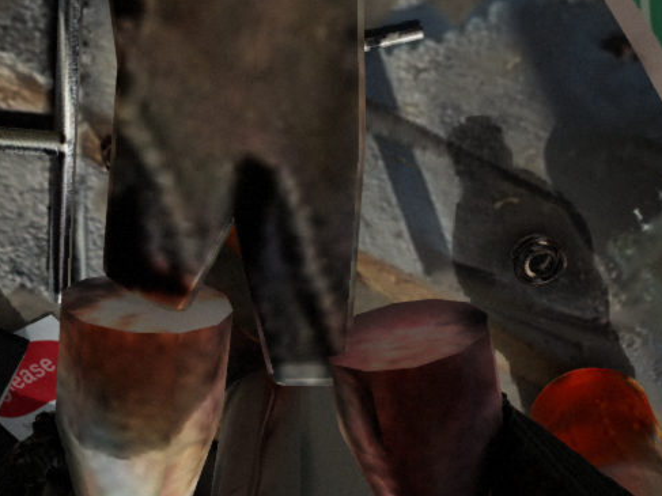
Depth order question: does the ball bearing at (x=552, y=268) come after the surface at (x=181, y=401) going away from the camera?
yep
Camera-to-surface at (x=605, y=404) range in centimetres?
43.7 centimetres
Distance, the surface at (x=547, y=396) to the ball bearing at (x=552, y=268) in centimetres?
8.4 centimetres
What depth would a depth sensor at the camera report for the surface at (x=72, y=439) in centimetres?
8.2 centimetres
